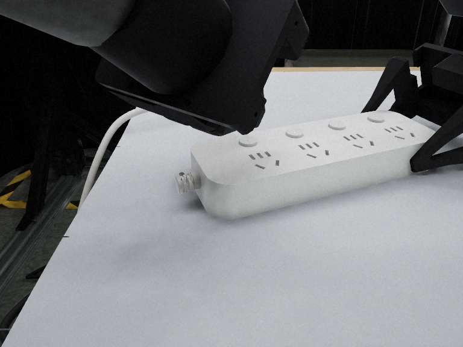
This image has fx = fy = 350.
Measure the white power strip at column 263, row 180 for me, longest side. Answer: Approx. 194 millimetres
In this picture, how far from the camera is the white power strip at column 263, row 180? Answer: Approx. 235 millimetres
